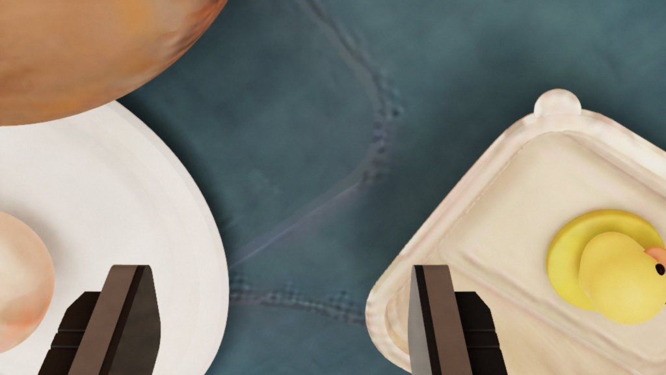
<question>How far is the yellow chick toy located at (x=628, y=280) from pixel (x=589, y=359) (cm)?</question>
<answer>7.2</answer>
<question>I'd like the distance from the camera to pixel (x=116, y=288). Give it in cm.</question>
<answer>14.2</answer>
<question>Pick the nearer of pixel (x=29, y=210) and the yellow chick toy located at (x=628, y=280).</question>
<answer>yellow chick toy located at (x=628, y=280)</answer>
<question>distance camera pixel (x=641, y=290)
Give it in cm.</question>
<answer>28.8</answer>
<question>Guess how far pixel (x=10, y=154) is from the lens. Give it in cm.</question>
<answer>33.0</answer>
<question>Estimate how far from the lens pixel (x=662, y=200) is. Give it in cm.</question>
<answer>31.6</answer>
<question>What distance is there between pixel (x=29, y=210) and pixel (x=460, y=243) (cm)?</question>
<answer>19.2</answer>
